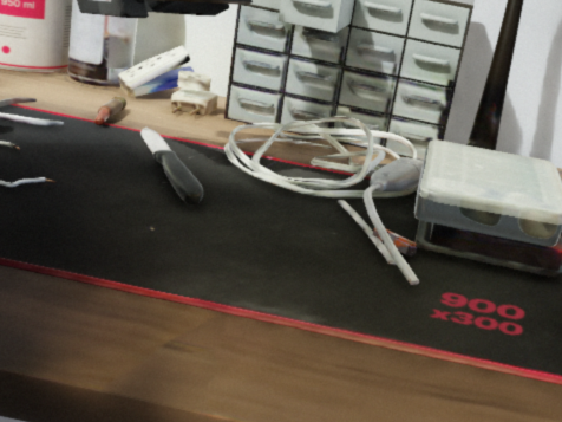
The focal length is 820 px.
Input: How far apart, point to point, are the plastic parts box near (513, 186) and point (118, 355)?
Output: The distance is about 32.6 centimeters.
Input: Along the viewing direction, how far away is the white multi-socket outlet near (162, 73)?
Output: Roughly 87.5 centimeters from the viewpoint.
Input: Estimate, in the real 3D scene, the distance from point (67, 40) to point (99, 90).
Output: Estimated: 7.7 centimeters.
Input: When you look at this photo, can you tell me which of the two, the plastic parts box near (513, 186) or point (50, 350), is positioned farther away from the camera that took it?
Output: The plastic parts box near (513, 186) is more distant.
